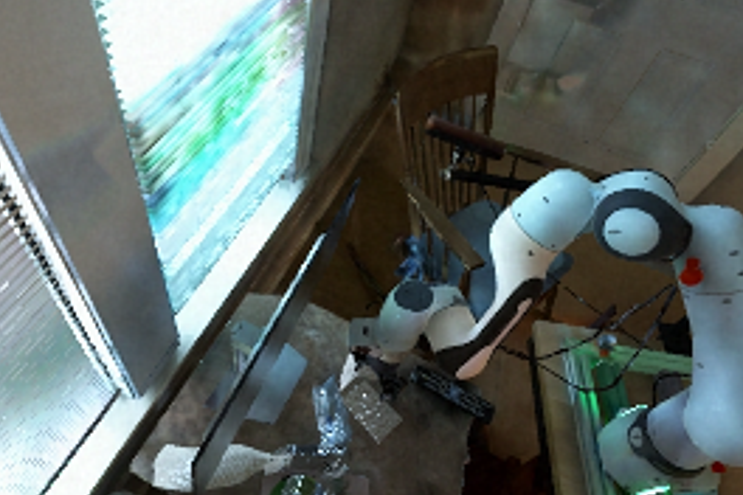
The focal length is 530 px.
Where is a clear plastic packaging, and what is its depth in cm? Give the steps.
Location: (302, 459)
Edge pixels: (270, 461), (354, 461)
Size in pixels = 354 − 270 = 84 px
Real size ≈ 17.9 cm
Distance = focal length × real size / size in pixels = 530 × 17.9 / 84 = 112.9 cm
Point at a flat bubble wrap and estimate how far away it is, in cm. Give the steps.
Location: (367, 397)
Edge pixels: (352, 392), (390, 431)
Size in pixels = √((390 − 352)² + (431 − 392)²) = 54 px
Real size ≈ 12.3 cm
Distance = focal length × real size / size in pixels = 530 × 12.3 / 54 = 120.7 cm
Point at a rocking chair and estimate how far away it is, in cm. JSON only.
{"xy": [423, 91], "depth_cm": 160.9}
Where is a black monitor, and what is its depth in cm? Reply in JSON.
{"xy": [249, 341], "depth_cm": 110.0}
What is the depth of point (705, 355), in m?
0.778
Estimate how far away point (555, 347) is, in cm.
125.3
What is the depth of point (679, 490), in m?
0.984
